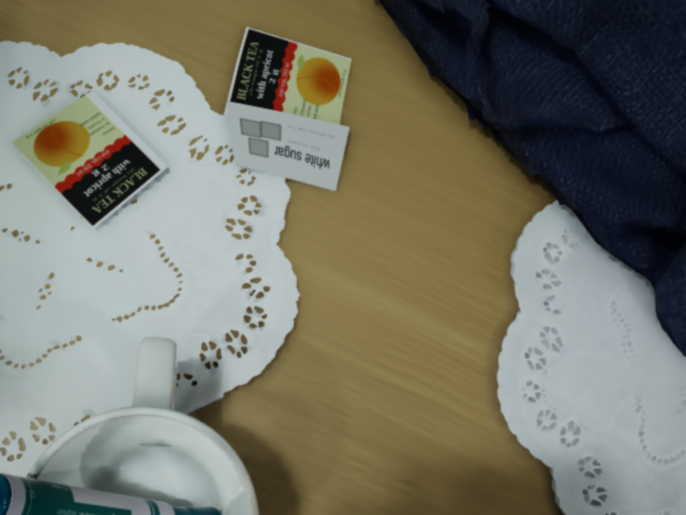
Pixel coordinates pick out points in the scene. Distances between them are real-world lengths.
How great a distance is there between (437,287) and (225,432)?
0.463ft

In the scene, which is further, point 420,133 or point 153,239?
point 420,133

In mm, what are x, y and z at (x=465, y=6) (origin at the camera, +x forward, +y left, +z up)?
(446, -67, 136)

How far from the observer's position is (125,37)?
470 millimetres

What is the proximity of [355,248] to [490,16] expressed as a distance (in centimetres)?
14.7

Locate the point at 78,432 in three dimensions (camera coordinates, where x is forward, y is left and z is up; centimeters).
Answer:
(32.8, 10.6, -7.0)

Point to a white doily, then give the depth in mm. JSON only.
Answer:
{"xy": [76, 290], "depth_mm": 428}

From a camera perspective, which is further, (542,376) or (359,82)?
(359,82)

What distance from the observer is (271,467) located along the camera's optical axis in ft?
1.385

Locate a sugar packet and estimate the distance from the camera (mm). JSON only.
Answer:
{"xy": [270, 137], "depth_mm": 460}

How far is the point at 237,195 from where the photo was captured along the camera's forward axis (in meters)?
0.455

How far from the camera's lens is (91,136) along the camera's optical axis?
444 mm

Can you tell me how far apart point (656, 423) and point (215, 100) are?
1.012 ft

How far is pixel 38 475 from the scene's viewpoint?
0.322 metres

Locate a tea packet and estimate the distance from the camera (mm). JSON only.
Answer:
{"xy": [91, 161], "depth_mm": 441}

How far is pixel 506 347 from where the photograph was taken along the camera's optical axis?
45.1cm

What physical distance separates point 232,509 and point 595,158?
27.4cm

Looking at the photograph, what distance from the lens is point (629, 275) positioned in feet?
1.579

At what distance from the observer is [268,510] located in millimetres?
417
